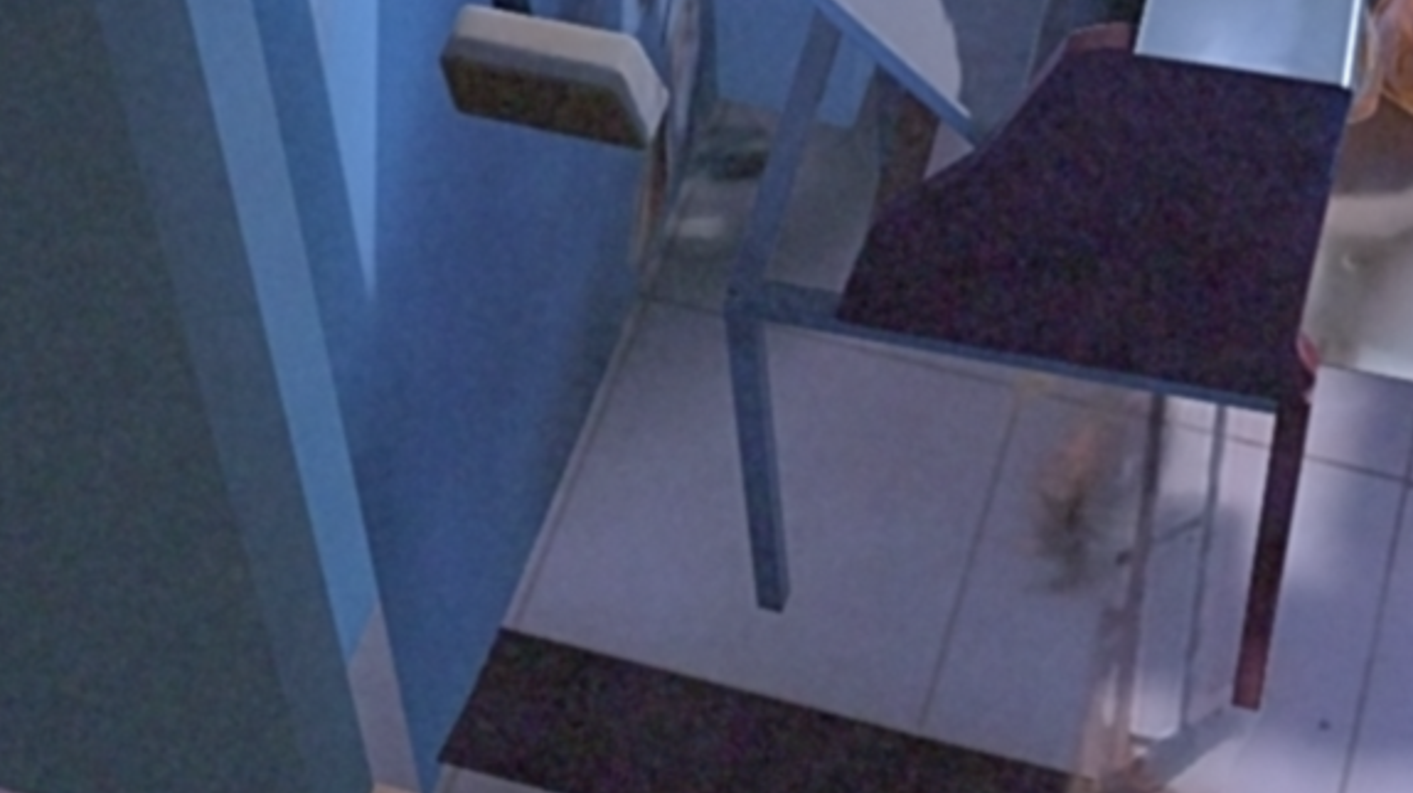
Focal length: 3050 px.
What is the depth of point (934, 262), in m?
2.414
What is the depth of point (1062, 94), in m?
2.211
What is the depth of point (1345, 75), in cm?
212.6
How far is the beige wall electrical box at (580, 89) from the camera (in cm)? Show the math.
True span ≈ 14.9 cm
Endpoints: (453, 26), (657, 127)
Apparent span = √((657 - 453)² + (127 - 26)²) = 228 px
Depth = focal length × true span / apparent span = 3050 × 14.9 / 228 = 199.3 cm
